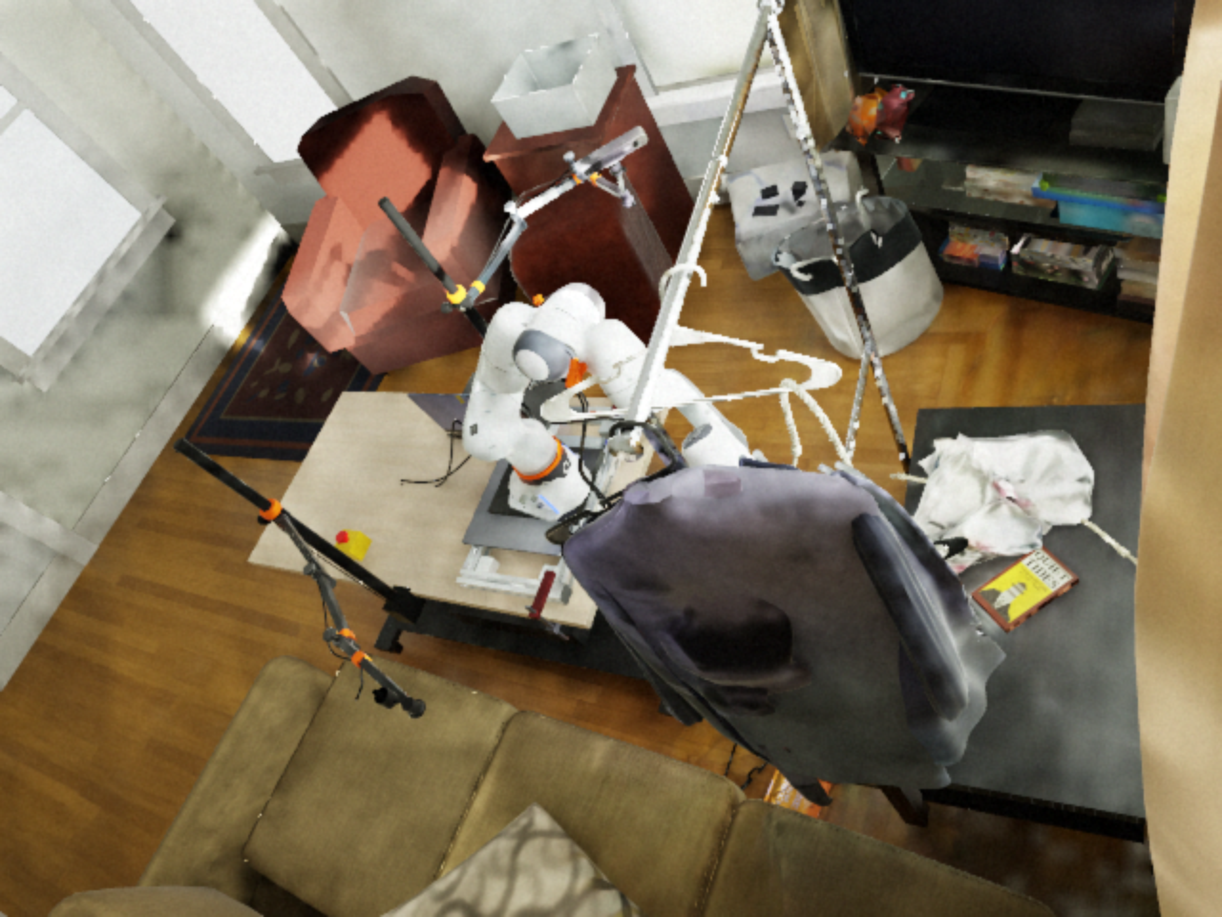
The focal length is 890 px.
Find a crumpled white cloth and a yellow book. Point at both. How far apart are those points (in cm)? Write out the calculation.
Crumpled white cloth: at (1014, 474), depth ≈ 195.3 cm
Yellow book: at (1037, 568), depth ≈ 186.1 cm
Offset in the image plane ≈ 19.5 cm
Depth offset = 195.3 − 186.1 = 9.2 cm
Straight-line distance = √(offset in the image plane² + depth offset²) = √(19.5² + 9.2²) = 21.6 cm
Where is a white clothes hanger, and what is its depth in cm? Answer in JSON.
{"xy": [829, 369], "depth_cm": 120.2}
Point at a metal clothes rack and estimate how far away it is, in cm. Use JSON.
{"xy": [730, 128], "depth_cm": 117.6}
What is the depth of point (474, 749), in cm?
223.8
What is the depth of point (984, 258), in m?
2.856
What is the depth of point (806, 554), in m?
1.062
